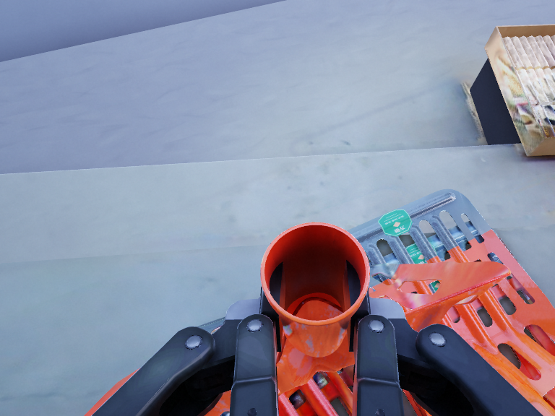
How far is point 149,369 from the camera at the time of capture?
10.5 centimetres

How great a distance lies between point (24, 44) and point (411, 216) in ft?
5.318

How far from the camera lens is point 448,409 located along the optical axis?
0.109 metres

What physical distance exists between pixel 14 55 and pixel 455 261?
171.3 cm

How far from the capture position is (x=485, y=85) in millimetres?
1153

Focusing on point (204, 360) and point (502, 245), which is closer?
point (204, 360)

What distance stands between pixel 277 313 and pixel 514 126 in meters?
1.166

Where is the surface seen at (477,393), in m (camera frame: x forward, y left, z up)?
(0.090, -0.053, -0.050)

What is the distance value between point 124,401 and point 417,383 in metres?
0.085

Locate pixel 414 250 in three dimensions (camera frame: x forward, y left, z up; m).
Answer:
(0.685, -0.273, -0.084)

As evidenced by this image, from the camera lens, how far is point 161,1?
1.577 metres

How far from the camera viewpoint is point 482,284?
203 mm

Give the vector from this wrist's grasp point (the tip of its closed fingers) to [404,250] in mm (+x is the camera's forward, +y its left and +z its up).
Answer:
(521, -233, -58)

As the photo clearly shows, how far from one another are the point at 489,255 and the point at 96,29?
5.384 feet

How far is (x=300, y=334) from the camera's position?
133mm

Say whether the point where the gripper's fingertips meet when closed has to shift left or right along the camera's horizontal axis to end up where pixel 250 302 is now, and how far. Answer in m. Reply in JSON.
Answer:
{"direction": "left", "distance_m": 0.026}

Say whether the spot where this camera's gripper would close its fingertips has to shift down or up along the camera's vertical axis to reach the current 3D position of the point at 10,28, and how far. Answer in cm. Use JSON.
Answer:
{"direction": "up", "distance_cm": 74.5}

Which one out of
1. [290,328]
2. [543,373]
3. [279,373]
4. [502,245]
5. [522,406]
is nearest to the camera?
[522,406]

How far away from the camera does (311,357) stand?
257 millimetres

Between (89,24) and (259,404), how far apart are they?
5.944ft

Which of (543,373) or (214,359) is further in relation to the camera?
(543,373)

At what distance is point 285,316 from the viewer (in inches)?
4.58

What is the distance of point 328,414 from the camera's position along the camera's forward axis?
0.568 metres

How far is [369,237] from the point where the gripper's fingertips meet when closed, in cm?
56.7

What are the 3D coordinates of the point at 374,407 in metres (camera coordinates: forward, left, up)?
(0.086, -0.024, -0.050)

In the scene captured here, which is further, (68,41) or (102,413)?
(68,41)

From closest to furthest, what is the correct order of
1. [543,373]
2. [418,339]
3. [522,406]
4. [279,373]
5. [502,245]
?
1. [522,406]
2. [418,339]
3. [279,373]
4. [543,373]
5. [502,245]
